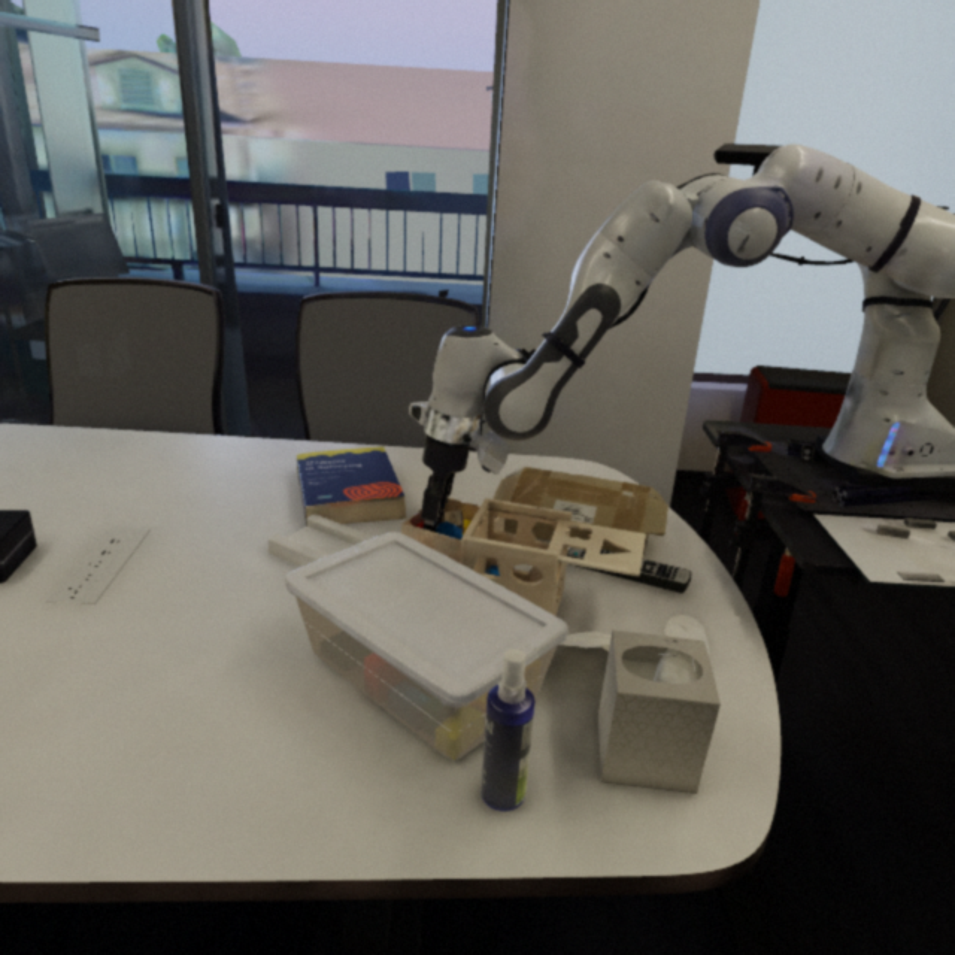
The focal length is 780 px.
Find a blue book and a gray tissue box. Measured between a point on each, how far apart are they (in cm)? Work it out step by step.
Blue book: pixel (336, 497), depth ≈ 141.2 cm
Gray tissue box: pixel (675, 715), depth ≈ 83.7 cm
Offset in the image plane ≈ 51.9 cm
Depth offset = 141.2 - 83.7 = 57.5 cm
Distance = √(offset in the image plane² + depth offset²) = √(51.9² + 57.5²) = 77.5 cm
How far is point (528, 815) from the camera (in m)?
0.839
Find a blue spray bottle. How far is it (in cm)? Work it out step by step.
Position in the image: (508, 751)
Edges: (483, 746), (529, 751)
Apparent size = √((529 - 483)² + (751 - 746)²) = 46 px
Actual size ≈ 4.8 cm
Depth = focal length × actual size / apparent size = 780 × 4.8 / 46 = 81.4 cm
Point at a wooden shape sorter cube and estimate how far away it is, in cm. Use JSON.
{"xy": [537, 585], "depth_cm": 110.0}
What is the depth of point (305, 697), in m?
0.991
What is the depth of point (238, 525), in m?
1.390
